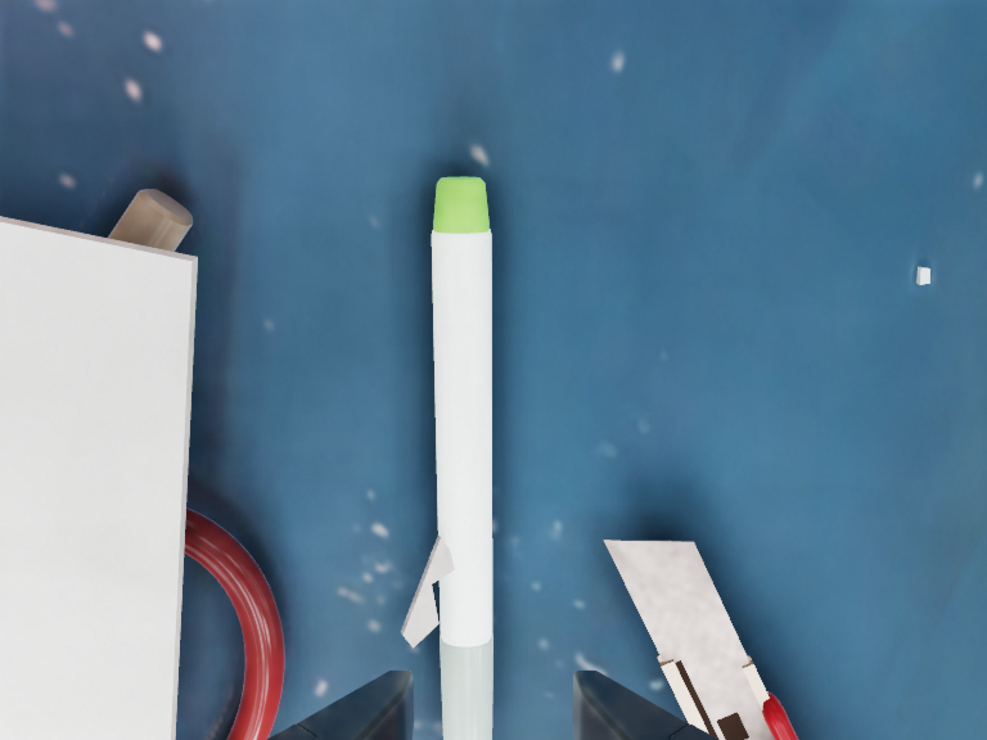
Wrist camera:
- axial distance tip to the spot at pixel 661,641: 3.9cm
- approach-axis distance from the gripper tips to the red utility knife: 3.9cm
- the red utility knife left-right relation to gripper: right
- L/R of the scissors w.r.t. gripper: left
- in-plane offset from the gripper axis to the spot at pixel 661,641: right 3.6cm / down 1.4cm
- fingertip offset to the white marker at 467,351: left 0.5cm / up 5.1cm / forward 3.5cm
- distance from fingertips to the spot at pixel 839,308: 10.2cm
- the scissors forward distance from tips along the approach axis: 3.6cm
